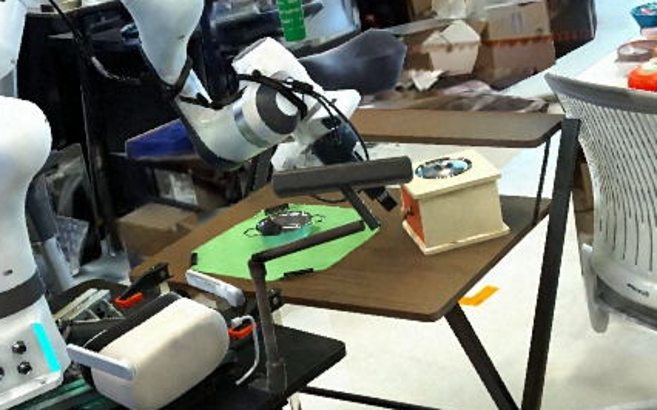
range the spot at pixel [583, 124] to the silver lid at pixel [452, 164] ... 0.9 ft.
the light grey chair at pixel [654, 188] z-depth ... 6.8 ft.
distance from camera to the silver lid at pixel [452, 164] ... 6.7 ft.
